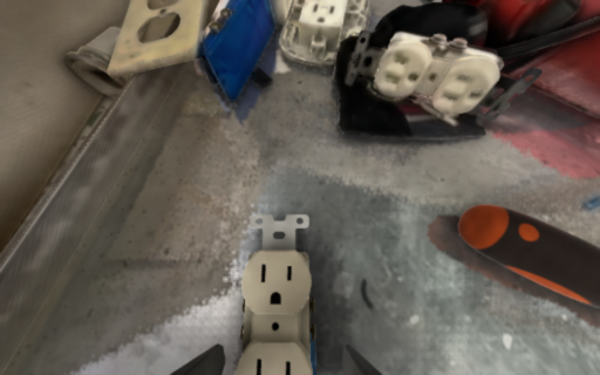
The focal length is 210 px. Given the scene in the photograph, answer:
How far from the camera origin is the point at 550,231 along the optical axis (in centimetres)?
10.0

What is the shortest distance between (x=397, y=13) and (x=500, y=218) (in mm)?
155

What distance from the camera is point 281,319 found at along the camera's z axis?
3.78 inches

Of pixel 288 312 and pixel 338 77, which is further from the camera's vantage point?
pixel 338 77

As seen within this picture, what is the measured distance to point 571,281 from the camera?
9.7 centimetres

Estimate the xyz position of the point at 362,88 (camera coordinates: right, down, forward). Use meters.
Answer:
(0.048, -0.076, 0.159)

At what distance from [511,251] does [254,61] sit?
20.7cm

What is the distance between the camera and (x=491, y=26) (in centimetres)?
13.5

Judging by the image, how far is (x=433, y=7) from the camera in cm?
14.8

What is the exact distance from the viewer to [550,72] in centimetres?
13.7

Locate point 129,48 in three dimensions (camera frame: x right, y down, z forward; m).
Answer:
(-0.124, -0.101, 0.150)

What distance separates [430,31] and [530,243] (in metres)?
0.147

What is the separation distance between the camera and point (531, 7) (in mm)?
124

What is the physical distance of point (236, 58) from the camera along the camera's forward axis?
149 mm

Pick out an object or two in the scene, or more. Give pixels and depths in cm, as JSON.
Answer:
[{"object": "cream cover plate", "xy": [128, 52], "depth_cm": 14.8}, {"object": "cream outlet", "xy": [427, 58], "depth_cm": 12.5}, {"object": "blue outlet", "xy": [234, 34], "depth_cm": 14.2}]

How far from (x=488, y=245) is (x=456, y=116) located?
9.4 centimetres

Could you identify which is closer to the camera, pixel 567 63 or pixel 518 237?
pixel 518 237

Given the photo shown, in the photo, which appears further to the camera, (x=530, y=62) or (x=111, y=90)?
(x=111, y=90)
